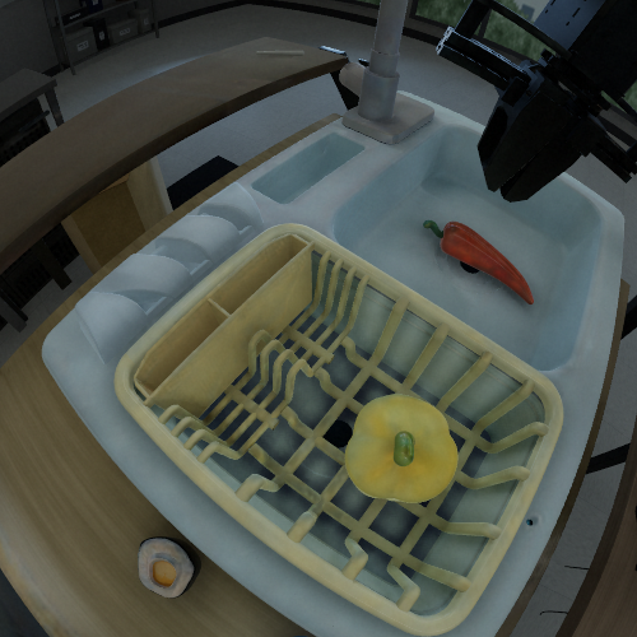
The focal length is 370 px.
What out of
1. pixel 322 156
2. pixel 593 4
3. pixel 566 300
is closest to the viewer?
pixel 593 4

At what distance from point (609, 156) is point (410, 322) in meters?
0.13

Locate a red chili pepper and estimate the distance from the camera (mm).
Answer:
[478,249], 255 mm

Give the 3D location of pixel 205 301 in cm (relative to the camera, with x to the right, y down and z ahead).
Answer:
(-5.4, -0.8, 16.9)

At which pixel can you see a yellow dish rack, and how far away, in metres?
(215, 307), 0.168 metres

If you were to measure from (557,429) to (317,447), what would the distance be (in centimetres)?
12.2

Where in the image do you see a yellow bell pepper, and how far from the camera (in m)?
(385, 458), 0.140 m

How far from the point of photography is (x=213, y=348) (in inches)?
6.43

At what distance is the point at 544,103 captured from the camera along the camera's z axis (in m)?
0.09

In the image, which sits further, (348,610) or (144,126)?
(144,126)

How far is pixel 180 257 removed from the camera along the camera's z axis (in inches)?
7.39

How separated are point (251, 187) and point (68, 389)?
0.16 metres

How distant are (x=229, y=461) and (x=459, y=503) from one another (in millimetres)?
130

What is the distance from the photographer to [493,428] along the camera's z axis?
193 millimetres

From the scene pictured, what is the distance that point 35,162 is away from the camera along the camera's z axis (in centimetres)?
25.4

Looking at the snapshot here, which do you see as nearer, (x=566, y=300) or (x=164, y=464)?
(x=164, y=464)

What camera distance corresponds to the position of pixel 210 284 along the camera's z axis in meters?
0.17

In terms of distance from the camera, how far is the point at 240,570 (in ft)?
0.38

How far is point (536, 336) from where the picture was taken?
0.782 ft

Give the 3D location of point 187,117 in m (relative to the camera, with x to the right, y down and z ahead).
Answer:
(-0.120, -0.178, 0.281)
